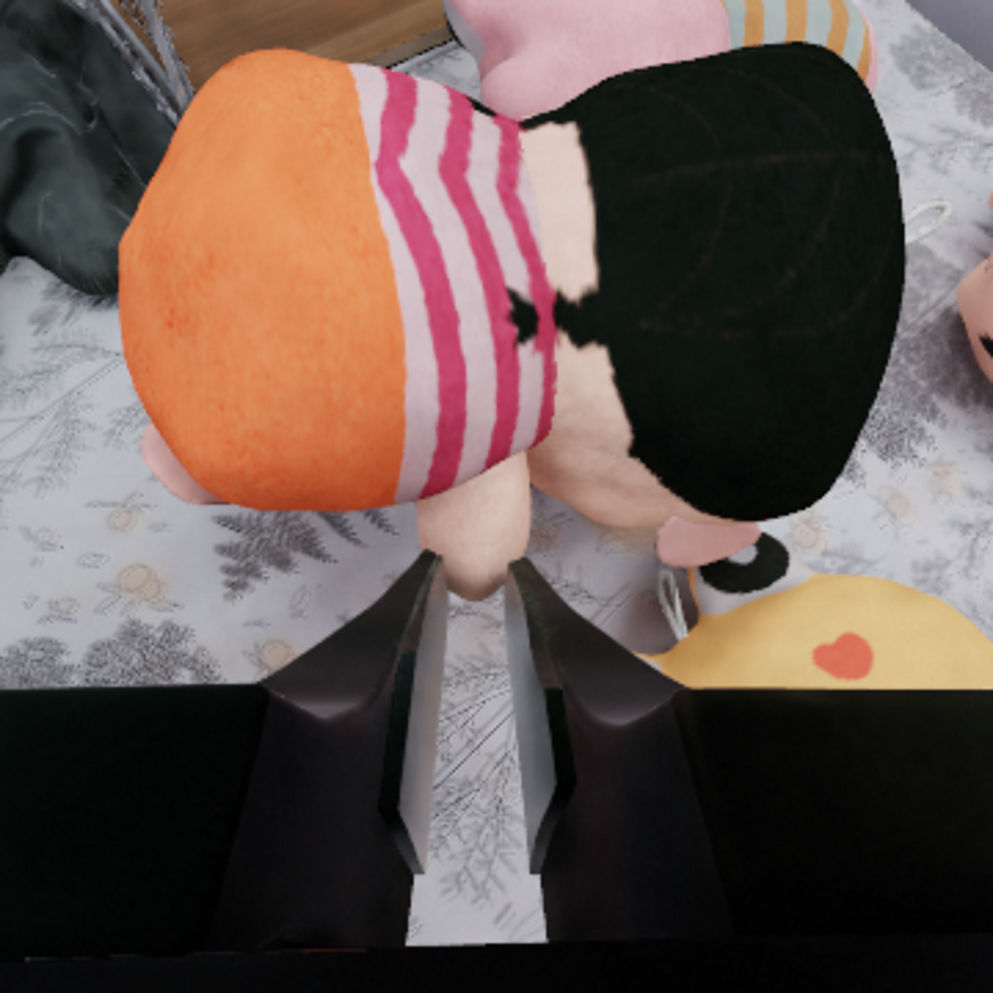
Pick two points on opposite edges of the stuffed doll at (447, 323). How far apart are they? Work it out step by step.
Actual span ≈ 14.8 cm
Edges: (121, 329), (899, 317)
Span in pixels = √((899 − 121)² + (329 − 317)²) = 778 px
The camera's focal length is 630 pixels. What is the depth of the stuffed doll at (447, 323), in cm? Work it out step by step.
Depth = focal length × actual span / span in pixels = 630 × 14.8 / 778 = 12.0 cm
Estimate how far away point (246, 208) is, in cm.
9.4
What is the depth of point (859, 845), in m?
0.030
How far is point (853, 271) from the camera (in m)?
0.122
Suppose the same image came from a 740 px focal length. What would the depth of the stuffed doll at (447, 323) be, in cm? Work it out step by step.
Depth = focal length × actual span / span in pixels = 740 × 14.8 / 778 = 14.1 cm
